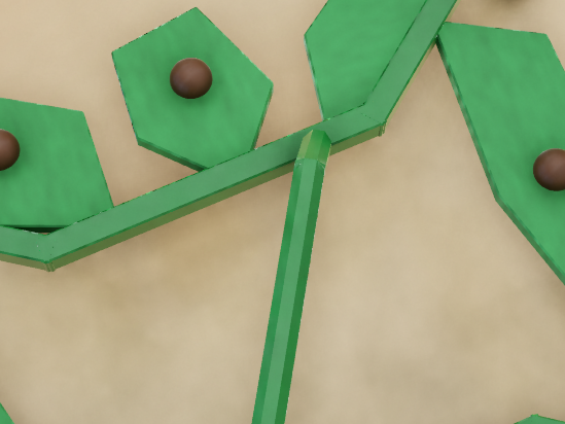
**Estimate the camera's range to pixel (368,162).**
11.3 inches

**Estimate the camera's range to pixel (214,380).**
10.6 inches

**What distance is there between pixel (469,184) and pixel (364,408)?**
1.8 inches

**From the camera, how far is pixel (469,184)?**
11.2 inches

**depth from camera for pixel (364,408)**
10.6 inches

